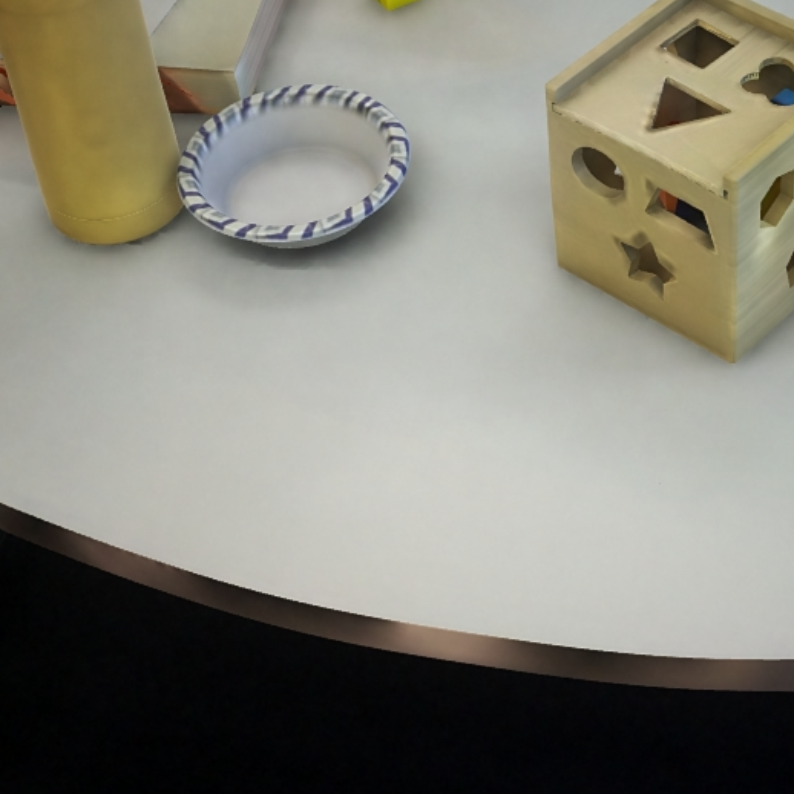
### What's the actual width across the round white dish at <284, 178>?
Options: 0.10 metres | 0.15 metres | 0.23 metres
0.15 metres

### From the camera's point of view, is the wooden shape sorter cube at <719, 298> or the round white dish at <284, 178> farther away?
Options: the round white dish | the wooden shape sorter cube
the round white dish

